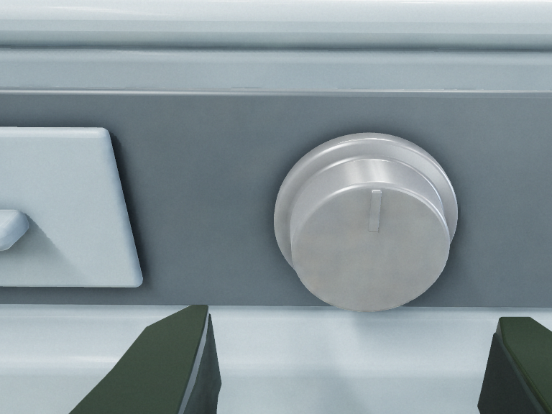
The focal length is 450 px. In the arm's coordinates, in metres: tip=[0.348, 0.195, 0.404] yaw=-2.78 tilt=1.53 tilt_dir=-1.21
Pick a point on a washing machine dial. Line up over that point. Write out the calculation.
Washing machine dial: pixel (397, 233)
Where the gripper would land: below the image
Error right in the image: about 0.013 m
Error up in the image: about 0.023 m
Image right, in the arm's axes = (cos(yaw), sin(yaw)) = (cos(-2.78), sin(-2.78)) = (-0.935, -0.354)
Image up, in the arm's axes = (-sin(yaw), cos(yaw)) = (0.354, -0.935)
Move = error right * image right + error up * image up = 0.013 * (-0.935, -0.354) + 0.023 * (0.354, -0.935) = (-0.004, -0.026) m
Target = tip + move = (0.348, 0.195) + (-0.004, -0.026) = (0.344, 0.169) m
Distance to move = sqrt((-0.004)^2 + (-0.026)^2) = 0.026 m
Lined up before moving (within 0.02 m)? 0.026 >= 0.02, so no
